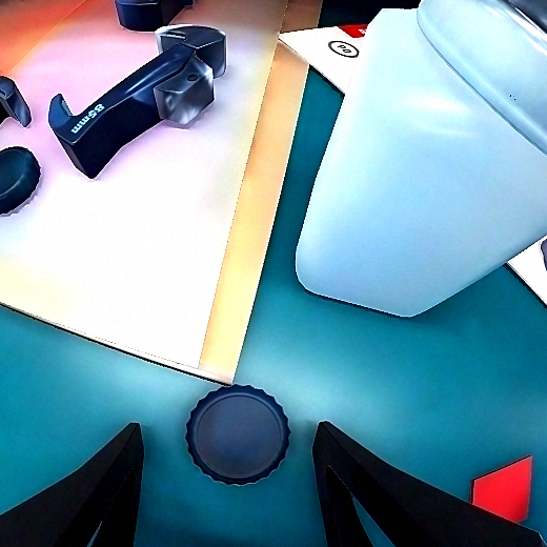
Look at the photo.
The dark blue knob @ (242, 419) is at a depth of 9.5 centimetres.
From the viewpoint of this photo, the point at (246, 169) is 13.9 centimetres away.
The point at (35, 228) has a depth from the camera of 11.2 centimetres.
